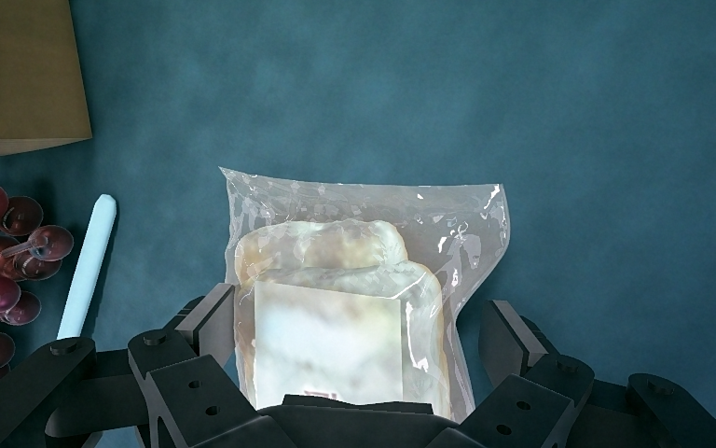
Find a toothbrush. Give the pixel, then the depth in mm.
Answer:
(103,207), 209 mm

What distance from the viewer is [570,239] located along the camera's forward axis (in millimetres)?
139

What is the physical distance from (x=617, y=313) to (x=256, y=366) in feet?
0.396

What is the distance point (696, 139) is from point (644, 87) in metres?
0.021

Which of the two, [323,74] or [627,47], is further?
[323,74]

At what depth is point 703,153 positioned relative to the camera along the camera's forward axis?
0.122m

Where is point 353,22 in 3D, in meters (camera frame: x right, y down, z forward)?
(-0.002, -0.074, 0.152)

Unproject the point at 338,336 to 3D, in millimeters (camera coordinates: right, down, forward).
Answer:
(-6, 33, 121)

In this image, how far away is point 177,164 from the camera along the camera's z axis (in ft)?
0.634

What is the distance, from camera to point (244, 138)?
17.8cm

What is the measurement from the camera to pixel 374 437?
0.248 ft

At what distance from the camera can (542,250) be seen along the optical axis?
0.469 feet

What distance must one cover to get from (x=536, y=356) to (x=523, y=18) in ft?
0.338

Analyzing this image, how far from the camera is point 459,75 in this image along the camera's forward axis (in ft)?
0.466

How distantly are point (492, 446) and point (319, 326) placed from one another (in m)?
0.065

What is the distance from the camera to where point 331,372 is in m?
0.123

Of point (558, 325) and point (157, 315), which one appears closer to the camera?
point (558, 325)

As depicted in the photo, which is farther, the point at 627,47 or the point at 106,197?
the point at 106,197
